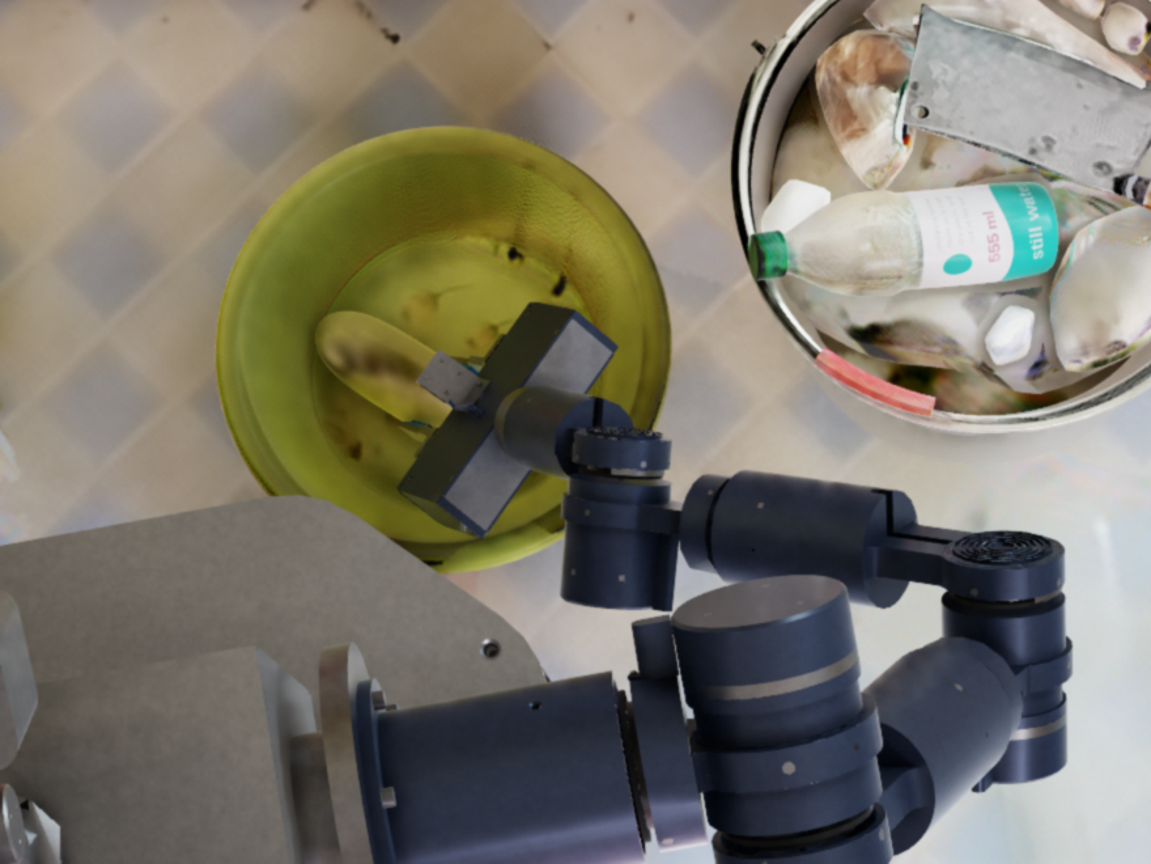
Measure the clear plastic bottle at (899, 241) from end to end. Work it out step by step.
True size ≈ 17.4 cm
Opposite edges: (787, 249), (1057, 231)
Size in the image = √((1057 − 787)² + (249 − 231)²) = 271 px
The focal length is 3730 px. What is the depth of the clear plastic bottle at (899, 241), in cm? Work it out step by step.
Depth = focal length × true size / size in the image = 3730 × 17.4 / 271 = 239.5 cm
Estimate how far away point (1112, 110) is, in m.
2.39
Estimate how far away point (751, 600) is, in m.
1.94
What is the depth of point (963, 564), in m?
2.19
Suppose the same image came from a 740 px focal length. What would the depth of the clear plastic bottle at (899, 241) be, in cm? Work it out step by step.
Depth = focal length × true size / size in the image = 740 × 17.4 / 271 = 47.5 cm
